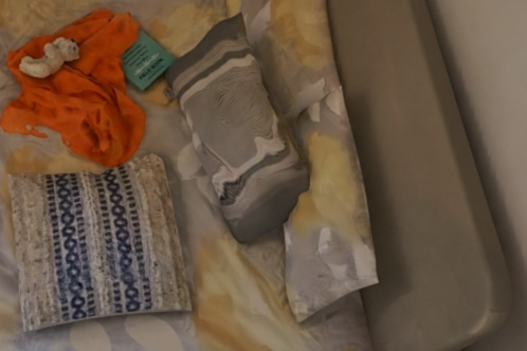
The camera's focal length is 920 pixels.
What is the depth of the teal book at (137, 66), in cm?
320.1
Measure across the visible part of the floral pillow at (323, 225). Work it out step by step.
Real size ≈ 60.3 cm
Opposite edges: (305, 108), (335, 301)
Size in the image = √((335 − 305)² + (301 − 108)²) = 195 px
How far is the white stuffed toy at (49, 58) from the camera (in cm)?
293.4
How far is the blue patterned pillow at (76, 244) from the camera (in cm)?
264.6
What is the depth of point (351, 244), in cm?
256.0
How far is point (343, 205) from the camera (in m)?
2.59
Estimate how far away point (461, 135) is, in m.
2.42
